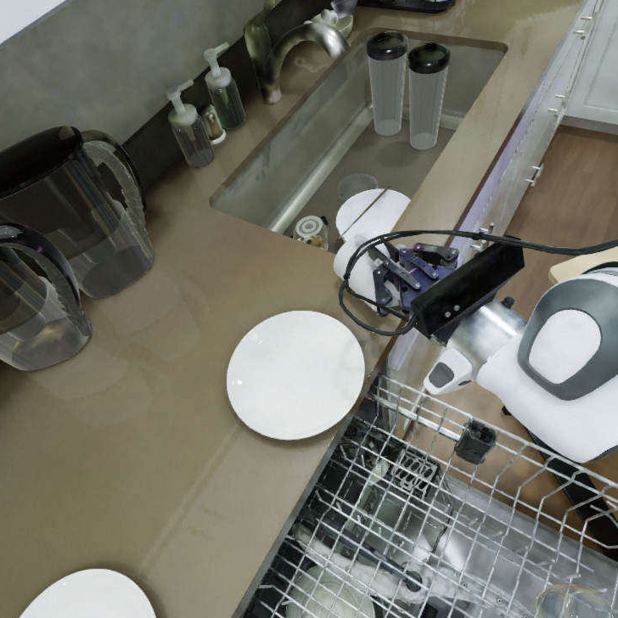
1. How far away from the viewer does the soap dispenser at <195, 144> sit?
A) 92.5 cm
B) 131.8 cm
A
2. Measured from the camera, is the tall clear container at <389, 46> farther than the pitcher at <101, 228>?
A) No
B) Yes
B
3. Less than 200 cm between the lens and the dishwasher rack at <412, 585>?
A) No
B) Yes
B
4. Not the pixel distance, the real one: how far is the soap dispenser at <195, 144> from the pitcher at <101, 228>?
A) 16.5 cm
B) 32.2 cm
B
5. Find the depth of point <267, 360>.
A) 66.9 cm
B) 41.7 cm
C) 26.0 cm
A
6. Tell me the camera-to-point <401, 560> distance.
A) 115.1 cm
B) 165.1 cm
A
